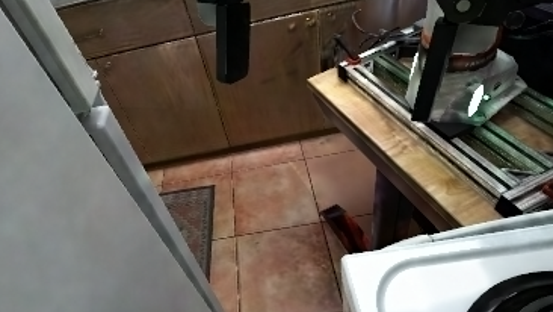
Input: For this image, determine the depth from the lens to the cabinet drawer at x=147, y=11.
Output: About 4.2 ft.
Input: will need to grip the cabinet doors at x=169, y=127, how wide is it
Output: About 1.3 ft.
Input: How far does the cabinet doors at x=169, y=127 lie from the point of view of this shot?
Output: About 5.4 ft.
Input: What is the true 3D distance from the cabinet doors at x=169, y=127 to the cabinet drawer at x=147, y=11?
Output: About 1.8 ft.
